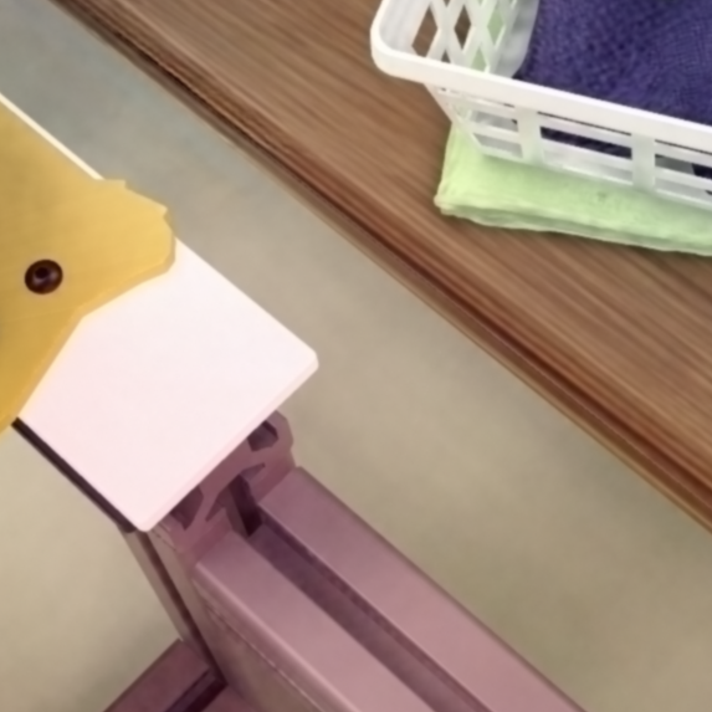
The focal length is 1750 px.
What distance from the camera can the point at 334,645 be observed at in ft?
1.384

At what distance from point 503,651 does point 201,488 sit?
0.081 m

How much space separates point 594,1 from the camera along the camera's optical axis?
1.628ft

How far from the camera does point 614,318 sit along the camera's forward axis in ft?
1.630

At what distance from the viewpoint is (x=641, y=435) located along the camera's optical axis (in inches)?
18.87

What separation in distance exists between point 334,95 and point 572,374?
0.398ft

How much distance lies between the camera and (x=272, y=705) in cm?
54.6

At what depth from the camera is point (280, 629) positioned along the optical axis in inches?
16.73

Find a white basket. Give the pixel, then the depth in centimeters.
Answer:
[520, 142], 49.3 centimeters

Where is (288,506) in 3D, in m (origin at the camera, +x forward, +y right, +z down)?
(0.440, -0.017, 0.038)

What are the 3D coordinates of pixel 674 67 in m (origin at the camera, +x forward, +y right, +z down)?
(0.503, 0.091, -0.083)

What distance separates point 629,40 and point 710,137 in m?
0.079

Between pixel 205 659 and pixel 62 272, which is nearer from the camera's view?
pixel 62 272

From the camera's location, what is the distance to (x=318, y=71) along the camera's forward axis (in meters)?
0.548

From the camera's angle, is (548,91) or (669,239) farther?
(669,239)

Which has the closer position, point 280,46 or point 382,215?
point 382,215

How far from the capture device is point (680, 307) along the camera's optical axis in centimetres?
49.6

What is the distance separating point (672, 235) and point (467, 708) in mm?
154
